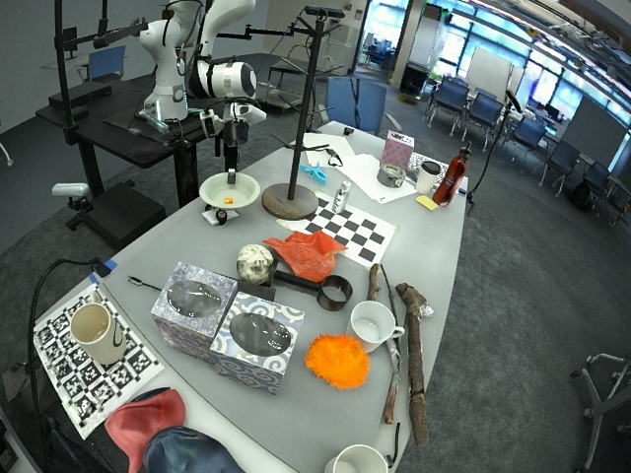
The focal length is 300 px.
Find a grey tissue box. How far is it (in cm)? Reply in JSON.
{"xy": [257, 362], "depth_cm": 37.6}
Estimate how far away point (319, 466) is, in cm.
37.8
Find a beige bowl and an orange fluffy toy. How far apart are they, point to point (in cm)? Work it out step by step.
Beige bowl: at (242, 189), depth ≈ 78.9 cm
Orange fluffy toy: at (344, 369), depth ≈ 44.9 cm
Gap in the image plane ≈ 42.4 cm
Depth gap = 78.9 - 44.9 = 34.0 cm
Straight-line distance = √(gap in the image plane² + depth gap²) = √(42.4² + 34.0²) = 54.3 cm
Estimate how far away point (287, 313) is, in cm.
44.4
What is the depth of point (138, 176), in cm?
206.1
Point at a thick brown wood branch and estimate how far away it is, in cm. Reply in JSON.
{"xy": [416, 365], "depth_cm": 52.1}
